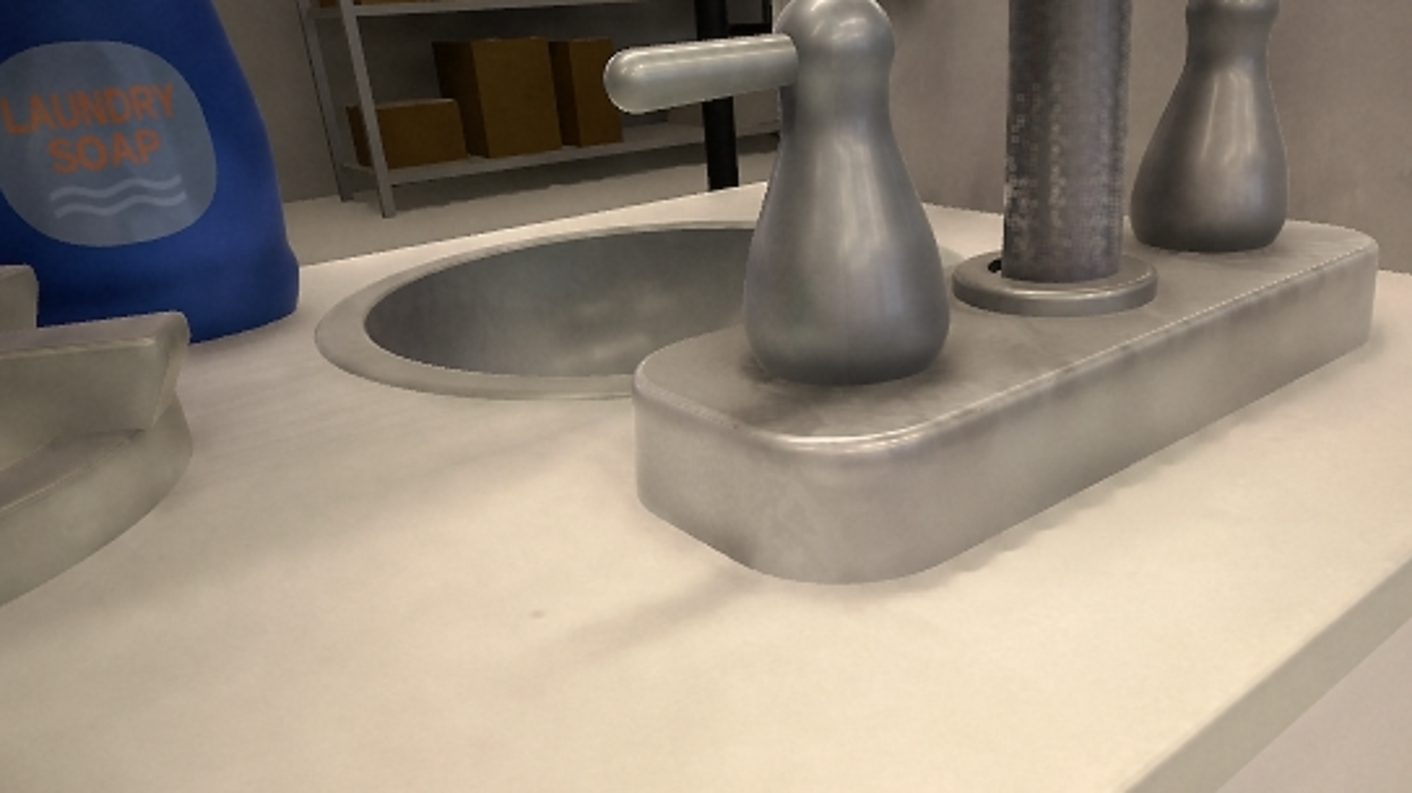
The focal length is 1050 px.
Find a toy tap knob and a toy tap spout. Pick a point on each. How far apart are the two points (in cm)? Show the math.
Toy tap knob: pixel (849, 175), depth ≈ 13.6 cm
Toy tap spout: pixel (1077, 87), depth ≈ 16.1 cm
Offset in the image plane ≈ 4.2 cm
Depth offset = 16.1 − 13.6 = 2.5 cm
Straight-line distance = √(offset in the image plane² + depth offset²) = √(4.2² + 2.5²) = 4.9 cm
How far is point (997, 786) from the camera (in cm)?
9.8
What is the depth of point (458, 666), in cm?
12.0
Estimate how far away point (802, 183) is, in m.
0.137
